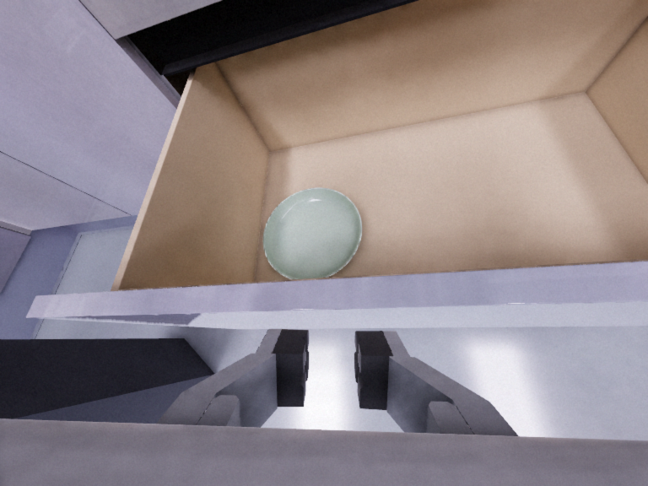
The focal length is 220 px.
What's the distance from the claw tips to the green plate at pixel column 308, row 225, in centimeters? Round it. 39 centimeters.
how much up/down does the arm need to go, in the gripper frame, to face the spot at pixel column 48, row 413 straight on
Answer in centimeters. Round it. Down: 19 centimeters.
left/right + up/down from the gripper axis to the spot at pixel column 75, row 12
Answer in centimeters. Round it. Left: 28 centimeters and up: 27 centimeters.
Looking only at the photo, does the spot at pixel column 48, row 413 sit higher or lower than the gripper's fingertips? Lower.
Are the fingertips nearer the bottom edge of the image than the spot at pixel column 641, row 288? Yes.
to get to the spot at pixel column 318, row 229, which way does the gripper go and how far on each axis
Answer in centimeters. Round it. Left: 3 centimeters, up: 2 centimeters and forward: 38 centimeters.
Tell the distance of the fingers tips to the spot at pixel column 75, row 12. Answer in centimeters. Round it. 43 centimeters.
